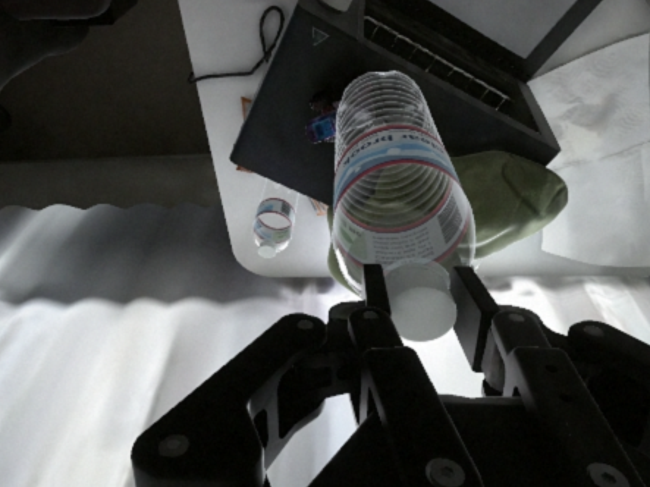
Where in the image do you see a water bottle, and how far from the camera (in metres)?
(380,210), 0.175 metres

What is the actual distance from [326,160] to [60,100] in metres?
1.361

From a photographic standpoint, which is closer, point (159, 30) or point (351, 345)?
point (351, 345)

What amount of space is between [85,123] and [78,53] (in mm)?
247

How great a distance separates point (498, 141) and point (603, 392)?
0.455 m

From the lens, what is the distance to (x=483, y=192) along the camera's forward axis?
0.523m

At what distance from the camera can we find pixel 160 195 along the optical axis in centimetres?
143.8

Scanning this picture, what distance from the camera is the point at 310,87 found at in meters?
0.501

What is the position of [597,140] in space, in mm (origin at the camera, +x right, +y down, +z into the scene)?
(454, -172, 745)

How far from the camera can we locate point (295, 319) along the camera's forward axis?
0.124 m

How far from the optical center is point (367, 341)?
0.378ft

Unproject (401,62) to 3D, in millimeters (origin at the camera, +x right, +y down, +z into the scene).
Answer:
(84, -199, 489)

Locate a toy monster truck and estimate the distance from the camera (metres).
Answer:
(325, 134), 0.496 metres

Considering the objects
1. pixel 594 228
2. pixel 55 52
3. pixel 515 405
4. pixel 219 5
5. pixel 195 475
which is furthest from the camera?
pixel 55 52

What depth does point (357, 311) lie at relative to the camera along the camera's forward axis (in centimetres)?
12.9

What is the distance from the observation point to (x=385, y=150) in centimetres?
20.2

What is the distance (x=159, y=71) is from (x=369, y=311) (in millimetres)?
1530

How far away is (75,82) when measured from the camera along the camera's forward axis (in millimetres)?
1469

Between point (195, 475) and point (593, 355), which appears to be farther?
point (593, 355)
